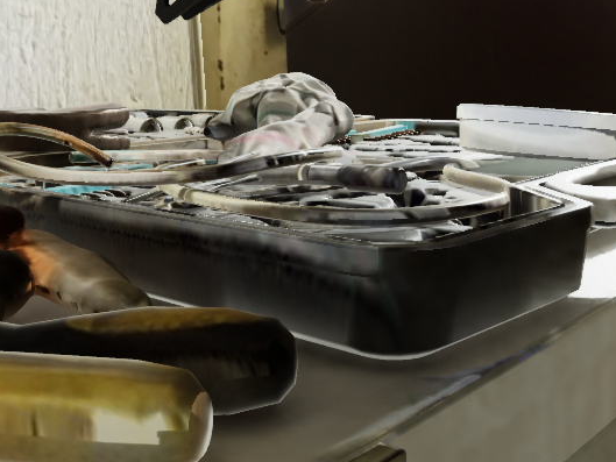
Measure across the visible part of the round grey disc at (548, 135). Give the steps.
Actual size ≈ 2.7 cm
Endpoints: (547, 159), (551, 109)
Size in the image = √((551 - 547)² + (159 - 109)²) = 50 px
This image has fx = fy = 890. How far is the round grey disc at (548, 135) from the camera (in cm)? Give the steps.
Distance = focal length · actual size / size in the image = 890 · 2.7 / 50 = 48.1 cm
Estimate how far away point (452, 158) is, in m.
0.510
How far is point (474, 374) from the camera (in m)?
0.261
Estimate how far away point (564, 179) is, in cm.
38.4
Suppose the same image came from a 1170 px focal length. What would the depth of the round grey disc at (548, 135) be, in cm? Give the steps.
Distance = focal length · actual size / size in the image = 1170 · 2.7 / 50 = 63.2 cm
